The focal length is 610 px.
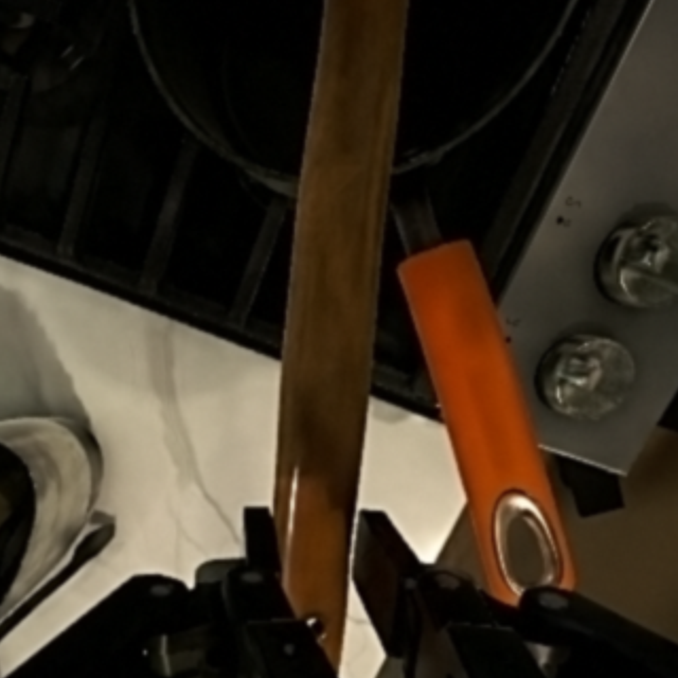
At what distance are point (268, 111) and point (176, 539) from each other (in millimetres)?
284

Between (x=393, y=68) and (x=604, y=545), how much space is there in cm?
140.2

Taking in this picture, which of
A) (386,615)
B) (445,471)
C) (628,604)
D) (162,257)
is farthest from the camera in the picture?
(628,604)

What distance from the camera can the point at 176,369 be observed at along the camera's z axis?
16.20 inches

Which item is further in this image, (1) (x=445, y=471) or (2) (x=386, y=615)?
(1) (x=445, y=471)

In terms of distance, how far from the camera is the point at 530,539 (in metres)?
1.347

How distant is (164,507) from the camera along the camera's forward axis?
0.414 m

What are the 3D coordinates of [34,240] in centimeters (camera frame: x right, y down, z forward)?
(-20.0, -6.4, 38.5)

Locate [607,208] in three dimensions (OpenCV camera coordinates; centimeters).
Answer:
(14.3, -6.6, 40.8)

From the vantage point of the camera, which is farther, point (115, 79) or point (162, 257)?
point (115, 79)

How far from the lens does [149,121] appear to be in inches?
16.81

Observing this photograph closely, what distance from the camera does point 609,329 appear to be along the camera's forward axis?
42.1 cm

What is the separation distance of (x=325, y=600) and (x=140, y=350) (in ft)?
0.959

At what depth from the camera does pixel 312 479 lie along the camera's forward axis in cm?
15.0

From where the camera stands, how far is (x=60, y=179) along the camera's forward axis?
0.426m

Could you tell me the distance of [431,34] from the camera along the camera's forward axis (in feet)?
1.237

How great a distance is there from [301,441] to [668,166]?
34.3 cm
